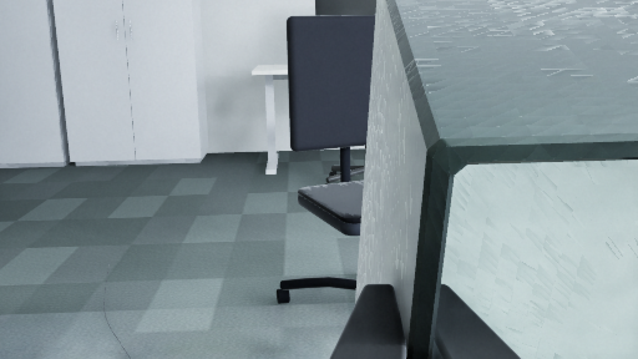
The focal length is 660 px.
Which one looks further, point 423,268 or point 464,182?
point 464,182

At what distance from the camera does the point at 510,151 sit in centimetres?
6.4

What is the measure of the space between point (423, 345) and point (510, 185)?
81 mm

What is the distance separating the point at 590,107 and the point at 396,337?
0.034 metres

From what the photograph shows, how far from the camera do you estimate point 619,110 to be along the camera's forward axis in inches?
2.68

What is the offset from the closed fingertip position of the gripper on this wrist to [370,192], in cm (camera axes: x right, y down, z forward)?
(-0.1, -1.7, 3.9)

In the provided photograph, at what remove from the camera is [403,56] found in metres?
0.087

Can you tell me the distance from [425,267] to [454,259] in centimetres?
9.3

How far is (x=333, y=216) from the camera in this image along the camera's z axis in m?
1.977

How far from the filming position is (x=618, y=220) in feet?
0.505

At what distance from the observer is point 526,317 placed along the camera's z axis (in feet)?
0.557

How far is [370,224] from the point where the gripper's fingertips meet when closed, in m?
0.039

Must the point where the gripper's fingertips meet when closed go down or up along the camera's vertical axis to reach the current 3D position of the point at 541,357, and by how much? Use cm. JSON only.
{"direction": "down", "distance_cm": 2.8}

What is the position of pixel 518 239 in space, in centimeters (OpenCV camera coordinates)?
(4.8, 1.4, 15.7)

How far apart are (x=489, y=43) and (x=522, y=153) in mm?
29

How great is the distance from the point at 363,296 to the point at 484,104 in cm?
3.1

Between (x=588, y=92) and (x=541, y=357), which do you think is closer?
(x=588, y=92)

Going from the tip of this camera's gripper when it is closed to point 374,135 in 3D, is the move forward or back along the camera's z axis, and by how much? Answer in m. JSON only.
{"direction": "forward", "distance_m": 0.033}

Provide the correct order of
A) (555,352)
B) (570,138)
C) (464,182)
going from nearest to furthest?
1. (570,138)
2. (464,182)
3. (555,352)

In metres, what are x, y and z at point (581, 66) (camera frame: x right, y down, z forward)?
(0.032, -0.014, 0.080)

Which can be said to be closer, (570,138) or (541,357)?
(570,138)

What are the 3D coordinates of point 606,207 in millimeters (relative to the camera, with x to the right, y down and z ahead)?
(66, 6, 152)

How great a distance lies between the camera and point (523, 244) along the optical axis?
0.519 ft

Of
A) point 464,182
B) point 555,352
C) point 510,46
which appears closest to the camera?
point 510,46

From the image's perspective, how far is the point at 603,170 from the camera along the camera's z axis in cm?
14.7

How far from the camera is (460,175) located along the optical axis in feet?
0.488
